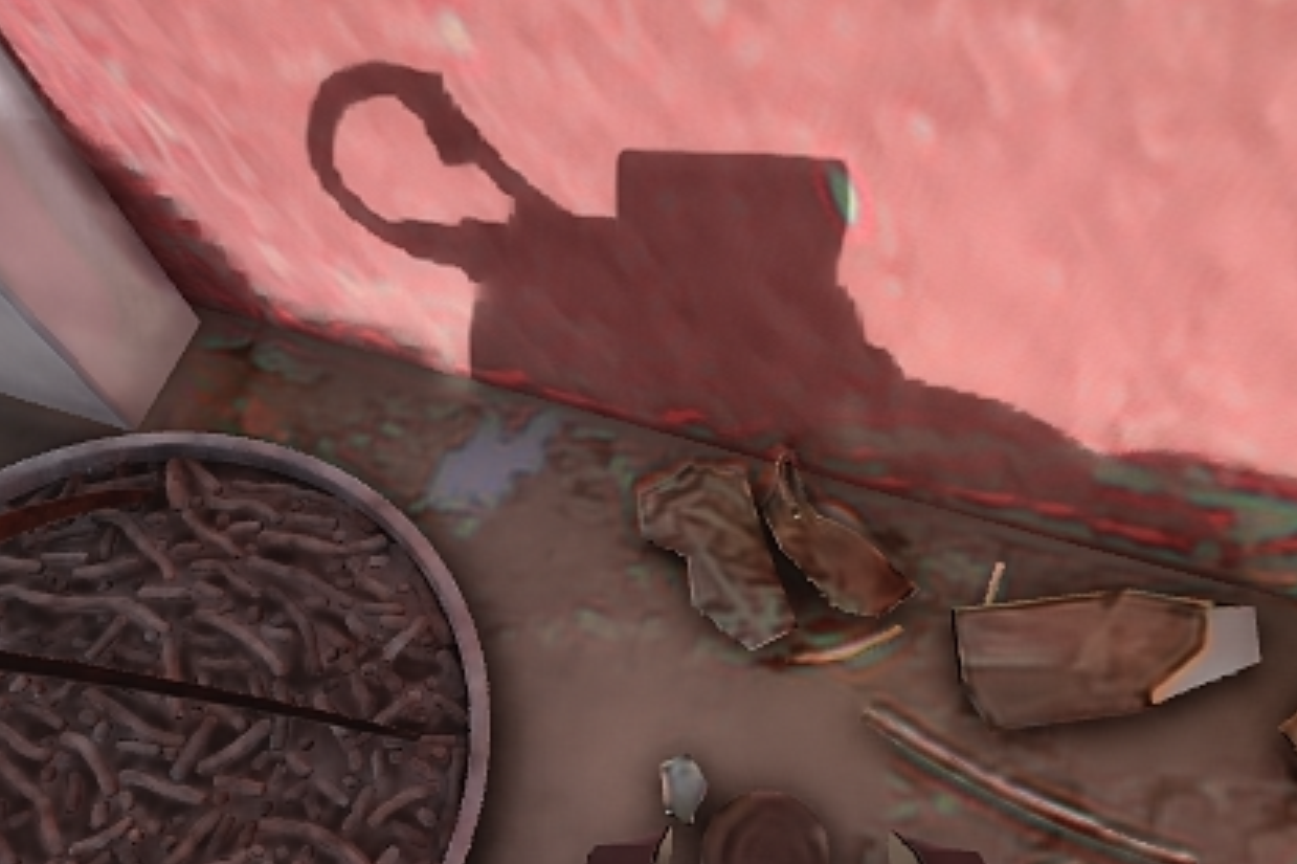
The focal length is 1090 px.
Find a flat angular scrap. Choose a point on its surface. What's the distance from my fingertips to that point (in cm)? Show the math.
Where the fingertips would meet: pixel (780, 842), depth ≈ 23.0 cm
Flat angular scrap: pixel (1000, 658), depth ≈ 25.9 cm
Ahead = object depth − fingertip depth = 25.9 − 23.0 = 2.9 cm
Right of the fingertips ≈ 5.2 cm
Down from the fingertips ≈ -3.6 cm
Distance = √(ahead² + right² + down²) = √(2.9² + 5.2² + (-3.6)²) = 7.0 cm
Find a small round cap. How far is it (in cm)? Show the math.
Position in the image: (745, 859)
Edge pixels: (700, 857), (829, 857)
Apparent size = 829 − 700 = 129 px
Real size ≈ 2.8 cm
Distance from the camera = focal length × real size ÷ apparent size = 1090 × 2.8 ÷ 129 = 23.7 cm
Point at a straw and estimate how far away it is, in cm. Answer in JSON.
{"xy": [1031, 809], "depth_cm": 25.0}
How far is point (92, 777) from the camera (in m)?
0.239
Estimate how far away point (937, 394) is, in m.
0.240
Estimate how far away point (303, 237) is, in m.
0.252
